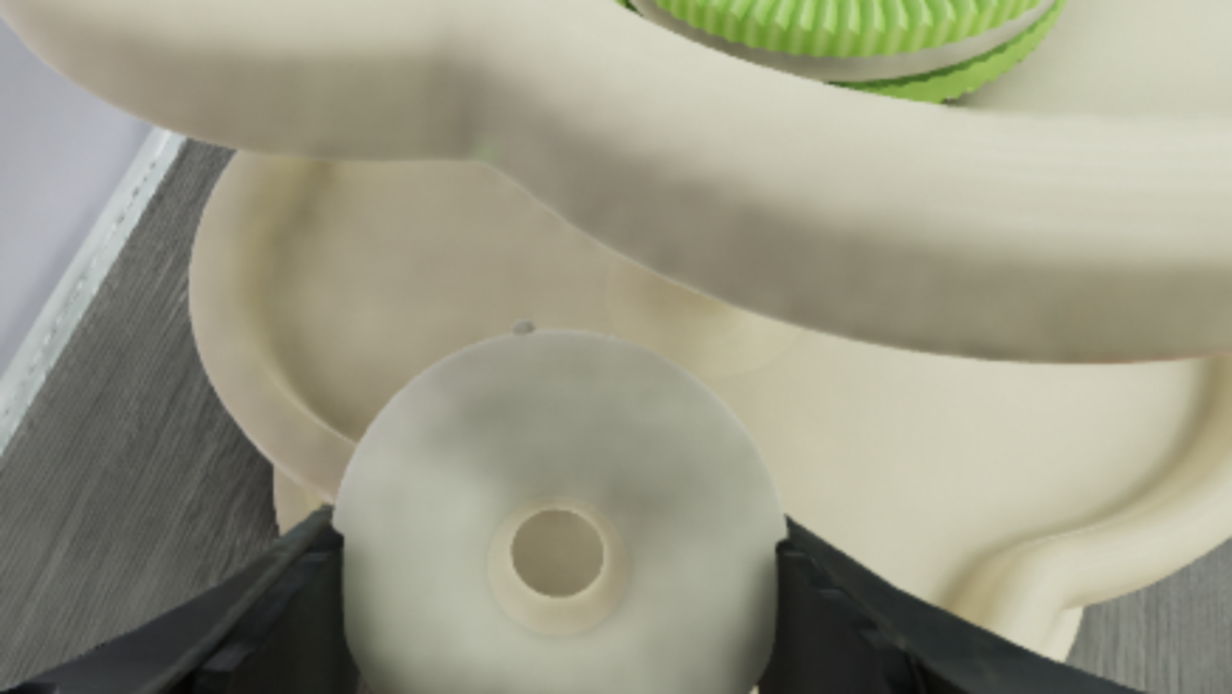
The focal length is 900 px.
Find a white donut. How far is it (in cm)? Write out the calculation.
Location: (658, 678)
Endpoints: (344, 534), (777, 581)
Size in the image = sqrt((777 - 344)**2 + (581 - 534)**2) = 436 px
Real size ~ 6.1 cm
Distance = focal length * real size / size in the image = 900 * 6.1 / 436 = 12.6 cm
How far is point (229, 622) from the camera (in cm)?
9.8
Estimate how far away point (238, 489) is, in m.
0.34
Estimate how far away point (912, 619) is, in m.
0.10
